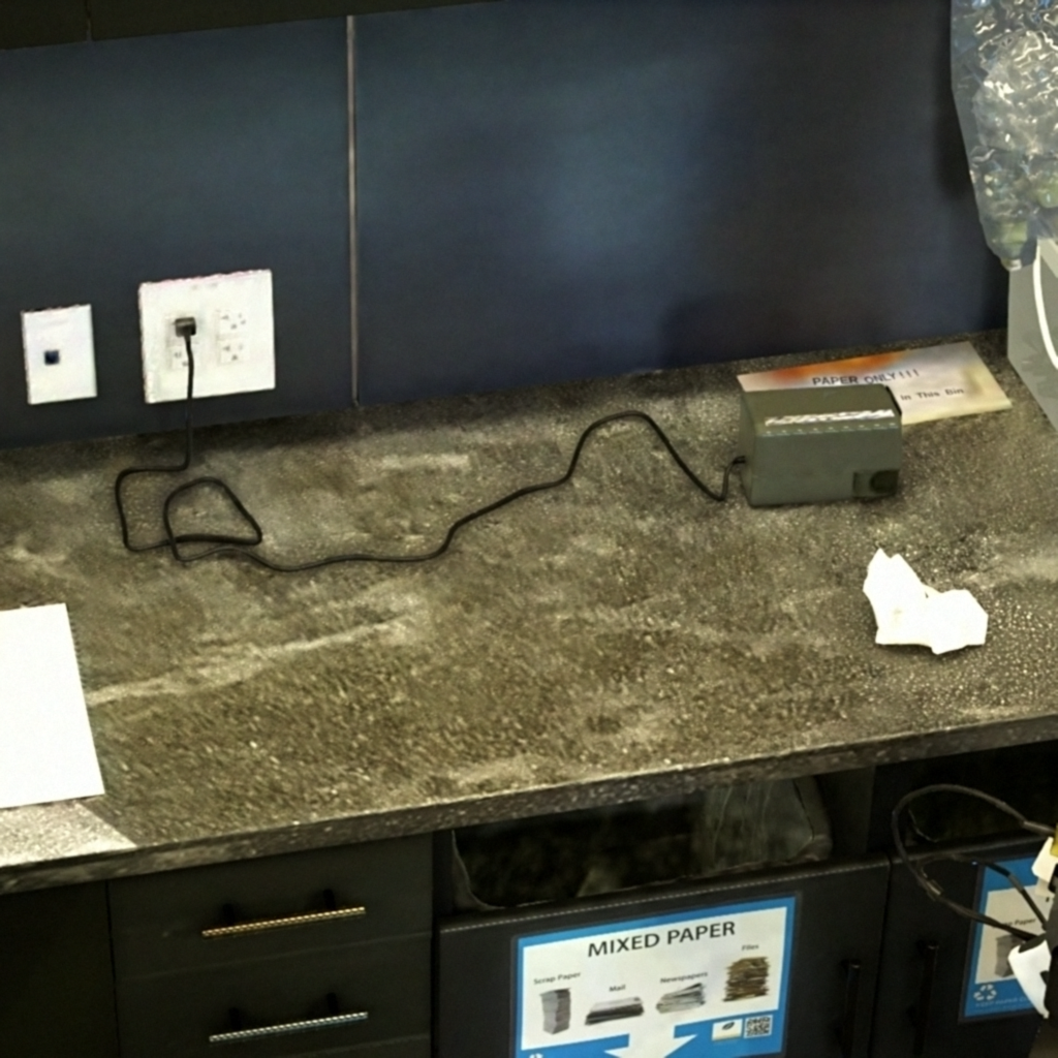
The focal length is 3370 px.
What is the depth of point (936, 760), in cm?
380.8
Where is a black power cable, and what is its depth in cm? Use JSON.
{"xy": [335, 559], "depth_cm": 338.6}
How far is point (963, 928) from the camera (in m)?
3.41
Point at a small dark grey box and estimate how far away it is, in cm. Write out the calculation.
Location: (840, 447)
Opposite edges: (736, 449), (901, 439)
Span in the image = sqrt((901 - 736)^2 + (449 - 439)^2) = 165 px
True span: about 17.3 cm
Distance = focal length * true span / span in the image = 3370 * 17.3 / 165 = 353.3 cm
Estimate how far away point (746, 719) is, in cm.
321.3
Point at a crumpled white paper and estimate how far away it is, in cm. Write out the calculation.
Location: (914, 614)
Opposite edges: (864, 592), (987, 616)
Span in the image = sqrt((987 - 864)^2 + (616 - 592)^2) = 125 px
True span: about 12.7 cm
Distance = focal length * true span / span in the image = 3370 * 12.7 / 125 = 342.4 cm
